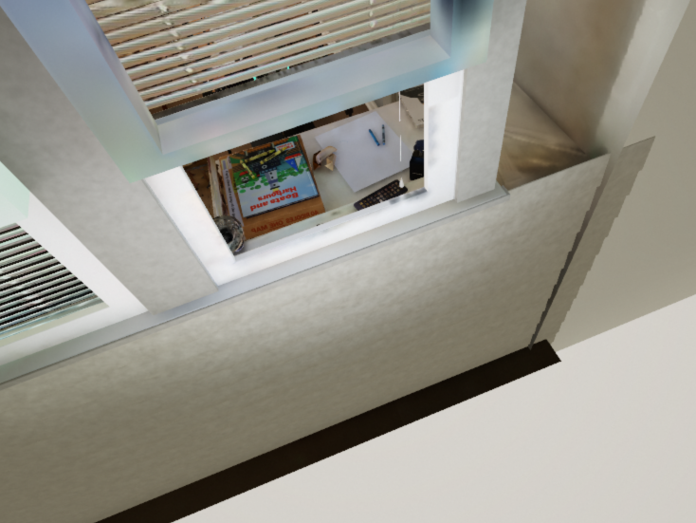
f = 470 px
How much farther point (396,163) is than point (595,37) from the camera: twenty-four centimetres.
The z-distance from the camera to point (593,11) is one hundred nine centimetres.
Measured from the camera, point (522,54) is one hundred forty-one centimetres away.
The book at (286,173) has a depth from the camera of one hundred thirty centimetres.
